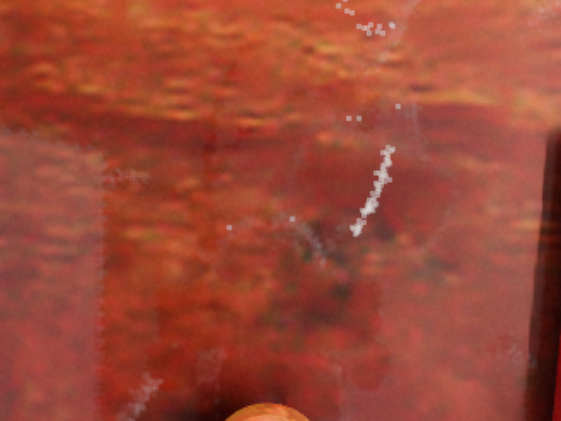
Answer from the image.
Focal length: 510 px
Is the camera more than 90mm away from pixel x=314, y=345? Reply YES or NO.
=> YES.
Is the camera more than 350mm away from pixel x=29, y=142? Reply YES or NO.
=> NO.
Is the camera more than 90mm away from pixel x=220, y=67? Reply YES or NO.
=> YES.
